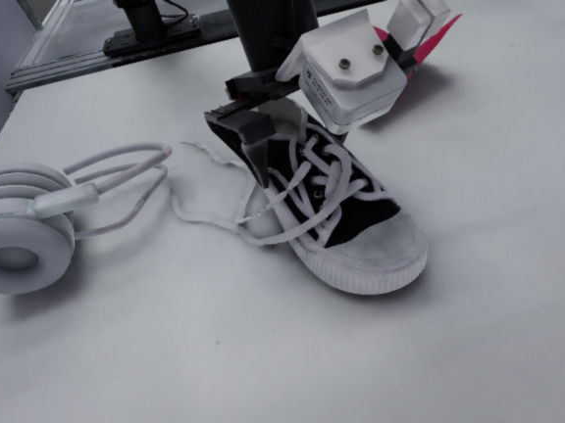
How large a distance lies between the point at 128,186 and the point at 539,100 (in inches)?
20.54

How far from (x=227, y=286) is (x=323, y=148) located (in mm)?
154

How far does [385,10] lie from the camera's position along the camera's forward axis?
62.9 cm

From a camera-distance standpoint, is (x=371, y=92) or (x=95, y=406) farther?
(x=95, y=406)

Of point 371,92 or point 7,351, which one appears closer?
point 371,92

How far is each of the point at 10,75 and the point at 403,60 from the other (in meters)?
0.828

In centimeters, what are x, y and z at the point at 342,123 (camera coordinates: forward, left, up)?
(16.5, -3.1, 4.5)

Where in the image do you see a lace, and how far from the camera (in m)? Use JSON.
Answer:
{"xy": [213, 155], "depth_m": 0.413}

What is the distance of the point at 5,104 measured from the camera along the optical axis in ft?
2.074

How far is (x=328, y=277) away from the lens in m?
0.270

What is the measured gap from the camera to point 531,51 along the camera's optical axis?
47.1 centimetres

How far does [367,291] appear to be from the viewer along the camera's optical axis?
0.845ft

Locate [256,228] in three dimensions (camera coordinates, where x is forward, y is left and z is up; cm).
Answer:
(33.4, 2.7, -1.8)

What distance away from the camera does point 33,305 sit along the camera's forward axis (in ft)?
1.025

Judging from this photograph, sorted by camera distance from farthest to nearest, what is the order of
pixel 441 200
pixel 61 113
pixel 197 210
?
1. pixel 61 113
2. pixel 197 210
3. pixel 441 200

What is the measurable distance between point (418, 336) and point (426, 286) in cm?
4.4

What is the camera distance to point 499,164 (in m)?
0.344

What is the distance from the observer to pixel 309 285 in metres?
0.286
